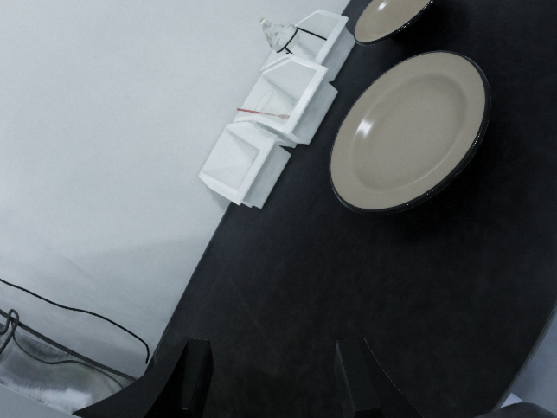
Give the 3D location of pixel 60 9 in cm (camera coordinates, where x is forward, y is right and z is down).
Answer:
(51.6, -56.7, -51.2)

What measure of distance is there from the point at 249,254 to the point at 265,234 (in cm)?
5.7

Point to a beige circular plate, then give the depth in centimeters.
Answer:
(388, 147), 35.4 centimeters

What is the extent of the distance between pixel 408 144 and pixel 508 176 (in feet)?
0.420

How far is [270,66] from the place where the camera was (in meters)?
0.702

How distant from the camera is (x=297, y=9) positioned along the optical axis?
0.764 metres

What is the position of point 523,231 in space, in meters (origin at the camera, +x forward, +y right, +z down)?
(0.199, 0.210, 0.020)

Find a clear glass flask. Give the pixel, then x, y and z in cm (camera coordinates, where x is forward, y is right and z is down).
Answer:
(282, 32), at (63.3, 0.9, -41.7)

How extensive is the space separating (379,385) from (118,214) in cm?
77.2

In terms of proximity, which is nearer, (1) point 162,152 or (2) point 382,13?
(2) point 382,13

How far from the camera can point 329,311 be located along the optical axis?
0.356 metres

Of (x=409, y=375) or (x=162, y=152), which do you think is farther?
(x=162, y=152)

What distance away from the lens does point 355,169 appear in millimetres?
370

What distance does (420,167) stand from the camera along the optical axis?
0.968ft

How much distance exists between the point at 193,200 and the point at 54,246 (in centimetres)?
41.8

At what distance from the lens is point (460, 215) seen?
0.263 meters

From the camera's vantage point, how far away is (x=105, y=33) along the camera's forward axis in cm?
58.9

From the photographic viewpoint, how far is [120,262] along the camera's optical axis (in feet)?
2.451

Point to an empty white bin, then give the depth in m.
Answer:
(254, 176), 0.594 m

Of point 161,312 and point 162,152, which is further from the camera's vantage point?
point 161,312
